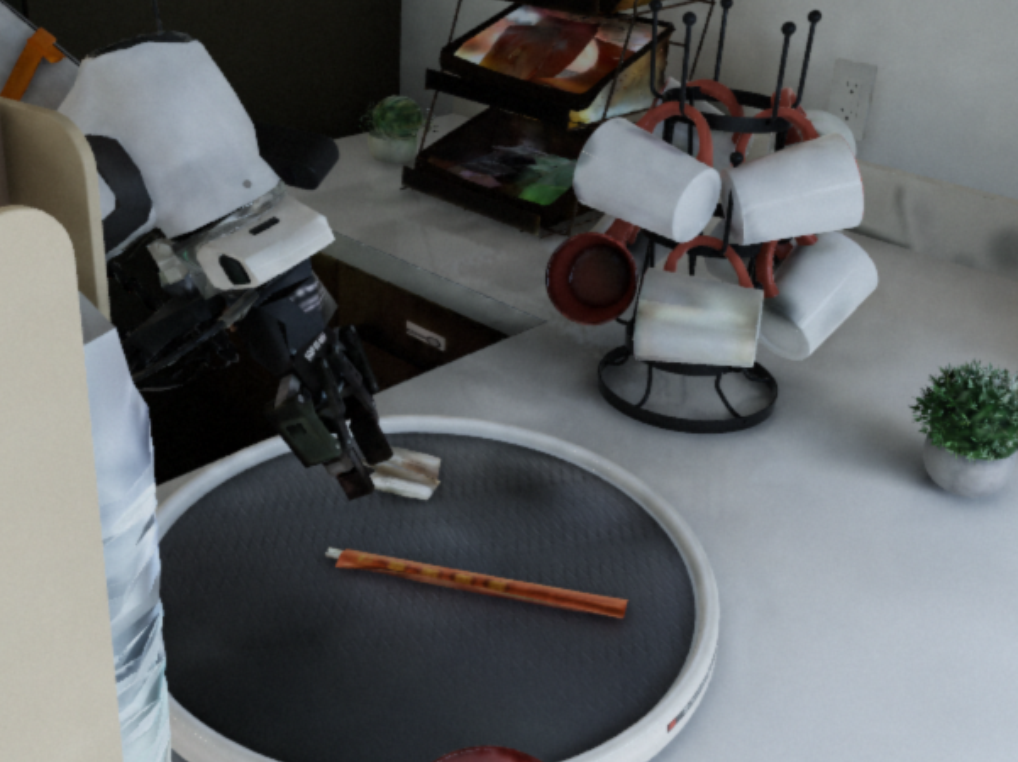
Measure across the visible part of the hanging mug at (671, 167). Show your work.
Physical span ≈ 13.0 cm
Endpoints: (589, 135), (721, 188)
Span in pixels = sqrt((721 - 589)^2 + (188 - 135)^2) = 142 px
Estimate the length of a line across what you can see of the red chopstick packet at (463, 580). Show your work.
Physical span ≈ 23.5 cm
Endpoints: (325, 555), (624, 609)
Span in pixels = sqrt((624 - 325)^2 + (609 - 555)^2) = 304 px
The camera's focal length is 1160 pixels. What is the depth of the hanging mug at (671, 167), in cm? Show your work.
Depth = focal length * physical span / span in pixels = 1160 * 13.0 / 142 = 106.2 cm
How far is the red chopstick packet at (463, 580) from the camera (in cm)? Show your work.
Depth = focal length * physical span / span in pixels = 1160 * 23.5 / 304 = 89.7 cm
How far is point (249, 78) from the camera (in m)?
2.039
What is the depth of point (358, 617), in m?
0.852
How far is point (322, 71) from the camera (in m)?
2.155
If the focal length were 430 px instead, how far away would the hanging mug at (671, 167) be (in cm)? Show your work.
Depth = focal length * physical span / span in pixels = 430 * 13.0 / 142 = 39.4 cm
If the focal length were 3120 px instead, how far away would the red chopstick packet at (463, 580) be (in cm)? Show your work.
Depth = focal length * physical span / span in pixels = 3120 * 23.5 / 304 = 241.2 cm
